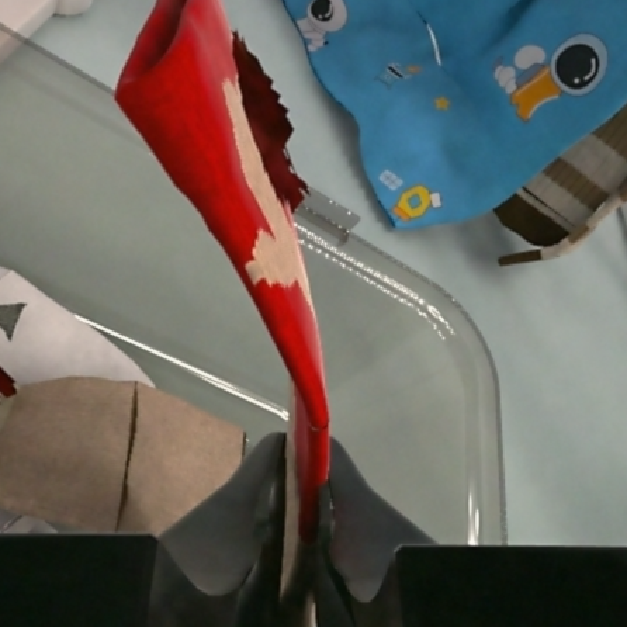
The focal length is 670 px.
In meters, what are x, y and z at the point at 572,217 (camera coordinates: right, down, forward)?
(0.190, -0.070, 0.514)

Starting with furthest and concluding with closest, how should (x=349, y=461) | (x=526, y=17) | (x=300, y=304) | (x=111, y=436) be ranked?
(x=526, y=17) > (x=111, y=436) > (x=349, y=461) > (x=300, y=304)

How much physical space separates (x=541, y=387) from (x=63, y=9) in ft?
1.322

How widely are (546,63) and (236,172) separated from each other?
1.341ft

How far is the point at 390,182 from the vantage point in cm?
48.2

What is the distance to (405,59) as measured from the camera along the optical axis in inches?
20.34

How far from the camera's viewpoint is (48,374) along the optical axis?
27.3cm

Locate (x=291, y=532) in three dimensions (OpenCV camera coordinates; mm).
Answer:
(-5, 52, 157)

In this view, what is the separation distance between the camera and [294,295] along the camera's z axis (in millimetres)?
100

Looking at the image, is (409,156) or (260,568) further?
(409,156)

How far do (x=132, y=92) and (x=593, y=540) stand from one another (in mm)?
460

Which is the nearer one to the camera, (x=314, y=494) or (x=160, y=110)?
(x=160, y=110)

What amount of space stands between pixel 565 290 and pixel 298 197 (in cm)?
51.9

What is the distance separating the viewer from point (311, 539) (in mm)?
111

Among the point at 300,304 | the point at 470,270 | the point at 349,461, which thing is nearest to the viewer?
the point at 300,304

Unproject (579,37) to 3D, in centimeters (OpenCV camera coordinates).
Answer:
(16.0, -16.6, 42.6)

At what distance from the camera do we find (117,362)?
0.295 meters

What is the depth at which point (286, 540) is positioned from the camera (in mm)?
156

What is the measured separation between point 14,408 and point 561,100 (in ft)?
1.204

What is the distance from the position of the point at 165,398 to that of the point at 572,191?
1.222ft

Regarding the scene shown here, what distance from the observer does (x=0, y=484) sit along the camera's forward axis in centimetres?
19.5

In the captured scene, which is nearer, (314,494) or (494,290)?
(314,494)

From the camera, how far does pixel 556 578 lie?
32 mm
